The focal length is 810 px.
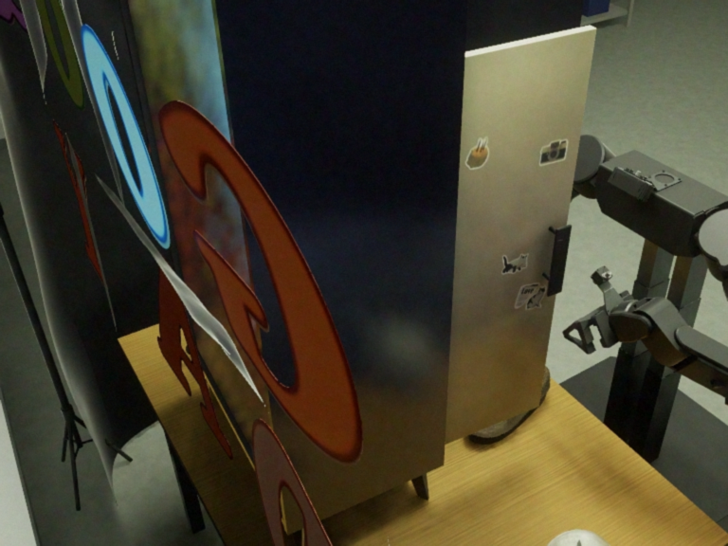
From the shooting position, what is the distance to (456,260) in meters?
1.258

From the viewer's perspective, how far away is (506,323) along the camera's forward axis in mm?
1399

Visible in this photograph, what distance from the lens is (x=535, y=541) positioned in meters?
1.491

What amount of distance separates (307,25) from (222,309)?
0.609m

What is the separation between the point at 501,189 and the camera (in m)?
1.220

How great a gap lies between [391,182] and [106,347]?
1642 mm

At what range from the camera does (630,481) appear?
1.594 m

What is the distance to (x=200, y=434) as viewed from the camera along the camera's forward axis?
68.06 inches

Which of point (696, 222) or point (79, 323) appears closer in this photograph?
point (696, 222)

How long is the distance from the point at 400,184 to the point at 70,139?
4.393 feet

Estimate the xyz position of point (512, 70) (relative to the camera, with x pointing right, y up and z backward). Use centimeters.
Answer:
(20.3, 27.8, -110.8)

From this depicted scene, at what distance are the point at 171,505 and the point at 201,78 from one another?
5.886ft

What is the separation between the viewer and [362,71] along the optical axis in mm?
969

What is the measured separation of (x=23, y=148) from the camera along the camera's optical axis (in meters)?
1.996

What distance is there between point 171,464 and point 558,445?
142.9 cm

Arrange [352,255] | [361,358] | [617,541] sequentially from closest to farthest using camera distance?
1. [352,255]
2. [361,358]
3. [617,541]

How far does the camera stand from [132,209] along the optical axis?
7.660 ft

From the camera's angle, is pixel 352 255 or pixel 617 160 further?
pixel 617 160

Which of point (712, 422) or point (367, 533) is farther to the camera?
point (712, 422)

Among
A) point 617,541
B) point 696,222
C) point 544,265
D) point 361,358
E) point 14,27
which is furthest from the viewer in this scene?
point 14,27

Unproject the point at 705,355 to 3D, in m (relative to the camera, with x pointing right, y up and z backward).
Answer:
(0.573, -0.139, -1.355)

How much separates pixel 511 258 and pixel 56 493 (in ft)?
6.145

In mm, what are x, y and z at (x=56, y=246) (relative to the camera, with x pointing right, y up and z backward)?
(-835, 71, -2194)
